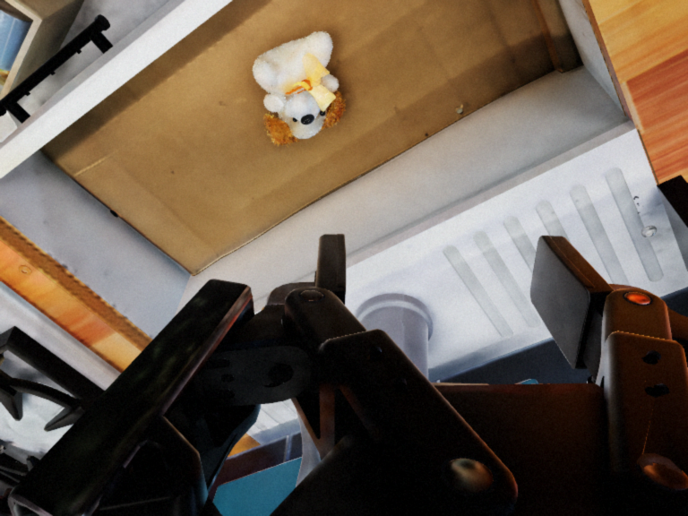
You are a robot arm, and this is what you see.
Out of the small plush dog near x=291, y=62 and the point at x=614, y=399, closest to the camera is the point at x=614, y=399.
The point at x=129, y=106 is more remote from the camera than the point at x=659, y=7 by 5 inches.
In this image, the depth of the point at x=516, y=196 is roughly 11 inches.
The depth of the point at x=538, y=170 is 11 inches.
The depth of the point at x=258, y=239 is 17 inches.
